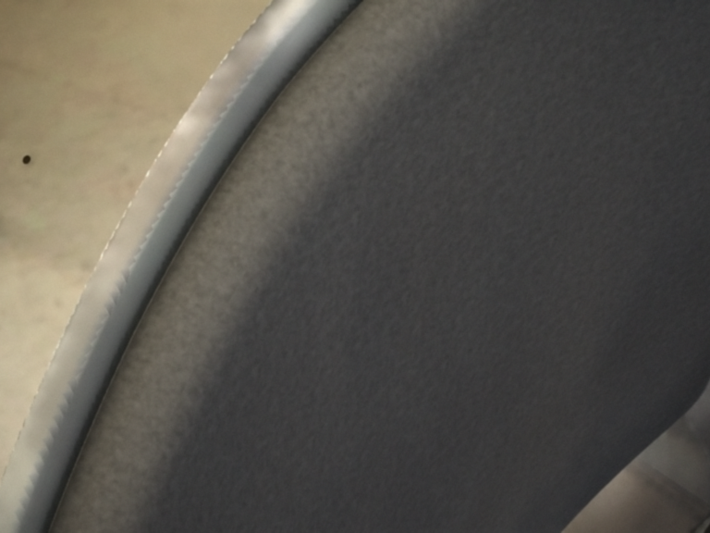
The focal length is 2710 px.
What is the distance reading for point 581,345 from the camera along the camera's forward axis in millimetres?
1155

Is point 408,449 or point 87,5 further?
point 87,5

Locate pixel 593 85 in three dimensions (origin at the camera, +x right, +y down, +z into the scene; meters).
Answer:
(0.089, -0.067, 1.009)

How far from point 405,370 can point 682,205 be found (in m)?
0.175

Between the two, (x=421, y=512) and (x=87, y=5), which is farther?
(x=87, y=5)

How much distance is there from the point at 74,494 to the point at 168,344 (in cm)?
5.7

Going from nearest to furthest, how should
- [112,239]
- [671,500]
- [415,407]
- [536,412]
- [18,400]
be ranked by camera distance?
[112,239], [415,407], [536,412], [671,500], [18,400]

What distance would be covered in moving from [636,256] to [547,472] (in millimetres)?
142

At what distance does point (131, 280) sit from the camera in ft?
2.912

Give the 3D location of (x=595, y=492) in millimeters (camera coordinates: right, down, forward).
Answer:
(119, 112, 1341)

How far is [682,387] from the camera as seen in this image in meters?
1.315

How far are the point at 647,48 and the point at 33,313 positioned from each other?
1.012 metres

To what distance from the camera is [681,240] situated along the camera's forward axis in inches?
45.55

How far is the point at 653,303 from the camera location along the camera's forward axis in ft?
3.895

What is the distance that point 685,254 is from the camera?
117.2 cm

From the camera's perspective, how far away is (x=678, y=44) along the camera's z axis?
1030 mm

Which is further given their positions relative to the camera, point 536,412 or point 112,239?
point 536,412

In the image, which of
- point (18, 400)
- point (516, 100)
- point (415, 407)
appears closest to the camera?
point (516, 100)

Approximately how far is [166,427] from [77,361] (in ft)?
0.118

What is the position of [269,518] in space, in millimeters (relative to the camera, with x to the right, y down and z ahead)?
(-30, 90, 962)

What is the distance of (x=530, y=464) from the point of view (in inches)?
47.26

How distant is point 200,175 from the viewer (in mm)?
901

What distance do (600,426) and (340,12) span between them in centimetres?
38.7
